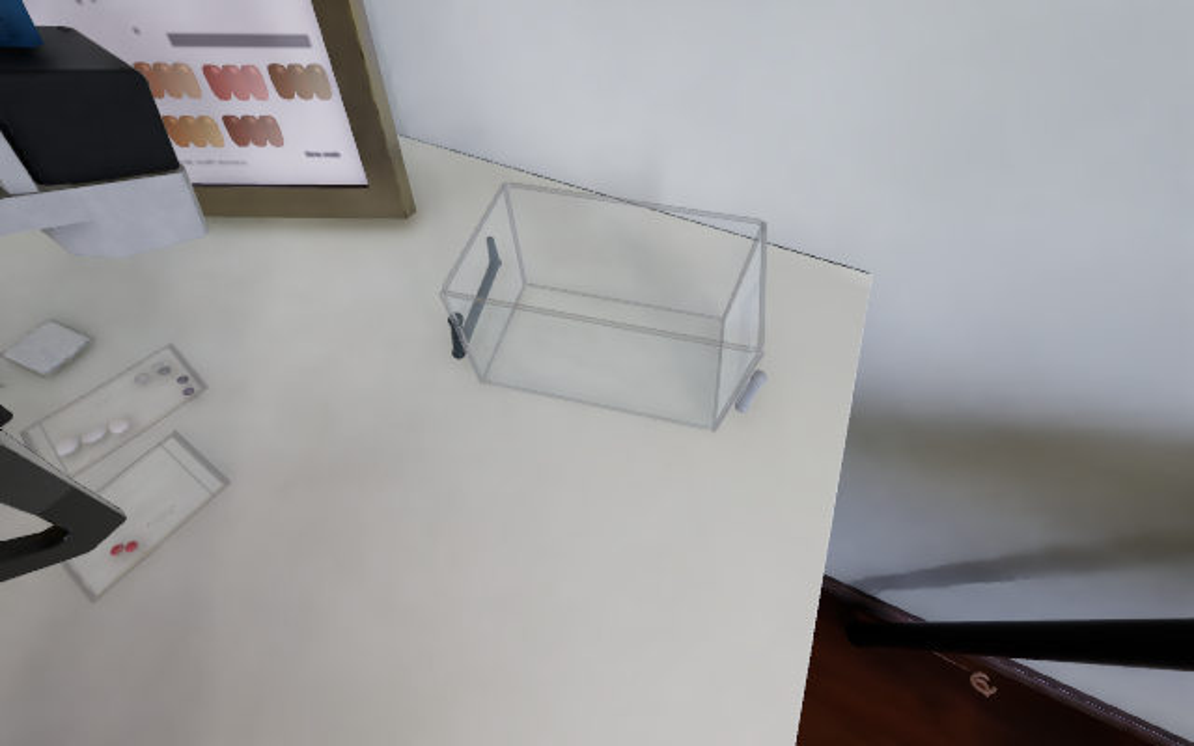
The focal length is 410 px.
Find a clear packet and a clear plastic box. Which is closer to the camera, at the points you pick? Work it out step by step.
Clear packet: at (131, 394), depth ≈ 22.5 cm
Clear plastic box: at (624, 327), depth ≈ 16.1 cm
Comparison: 16.1 < 22.5
Closer to the camera: clear plastic box
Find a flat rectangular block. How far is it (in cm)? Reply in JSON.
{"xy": [51, 345], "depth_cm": 23.9}
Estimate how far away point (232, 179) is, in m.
0.288
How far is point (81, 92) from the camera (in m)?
0.095
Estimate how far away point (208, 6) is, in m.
0.232
